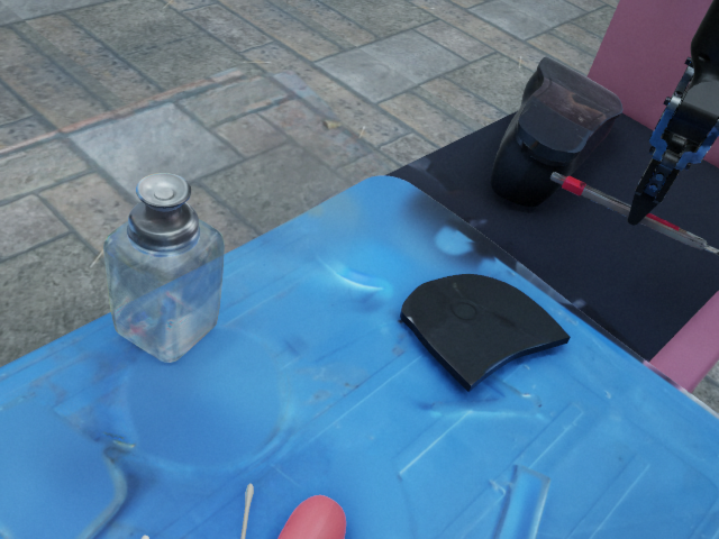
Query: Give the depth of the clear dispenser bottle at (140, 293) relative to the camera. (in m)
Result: 0.42
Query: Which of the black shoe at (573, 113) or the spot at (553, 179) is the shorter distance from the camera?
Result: spot at (553, 179)
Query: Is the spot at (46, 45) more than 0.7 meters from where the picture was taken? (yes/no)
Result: Yes.
